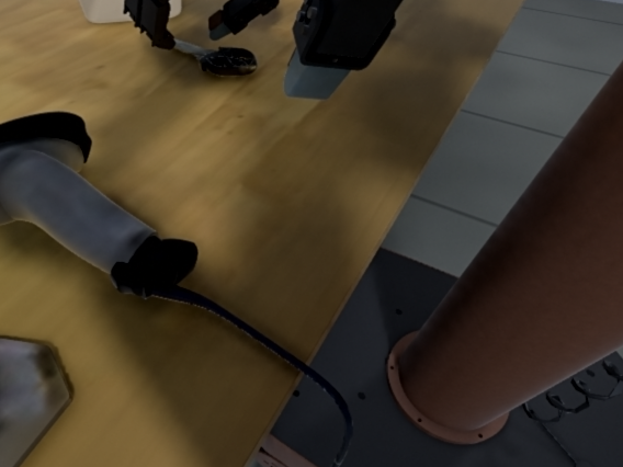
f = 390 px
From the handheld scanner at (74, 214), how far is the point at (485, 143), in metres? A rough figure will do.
1.70 metres

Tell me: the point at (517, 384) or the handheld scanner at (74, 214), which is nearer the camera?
the handheld scanner at (74, 214)

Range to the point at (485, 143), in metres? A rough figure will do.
1.70 metres

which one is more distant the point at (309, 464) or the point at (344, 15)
the point at (309, 464)

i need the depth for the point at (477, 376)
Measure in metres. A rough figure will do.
0.53 metres

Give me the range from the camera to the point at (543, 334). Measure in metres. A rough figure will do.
0.44 metres

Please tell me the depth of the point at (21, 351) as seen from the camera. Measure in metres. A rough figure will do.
0.19 metres

